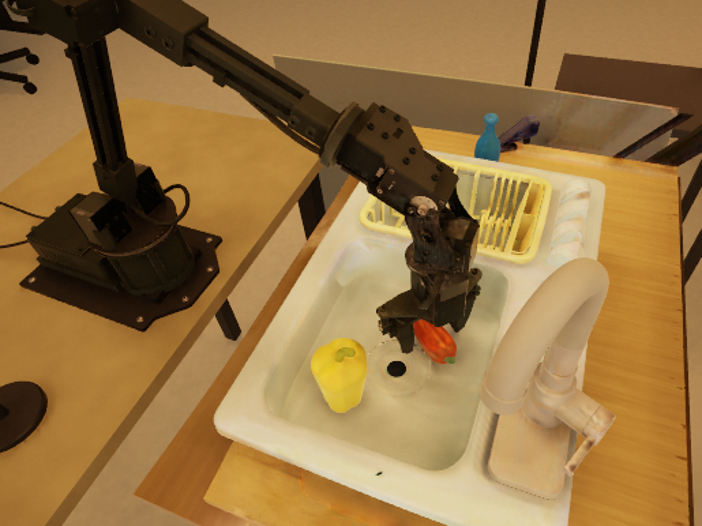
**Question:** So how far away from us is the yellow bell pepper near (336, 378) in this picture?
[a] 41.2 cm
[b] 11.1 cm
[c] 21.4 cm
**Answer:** a

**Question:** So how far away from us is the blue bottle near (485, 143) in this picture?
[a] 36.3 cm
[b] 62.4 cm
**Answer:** b

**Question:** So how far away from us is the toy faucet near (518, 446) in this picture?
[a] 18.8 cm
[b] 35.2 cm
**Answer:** b

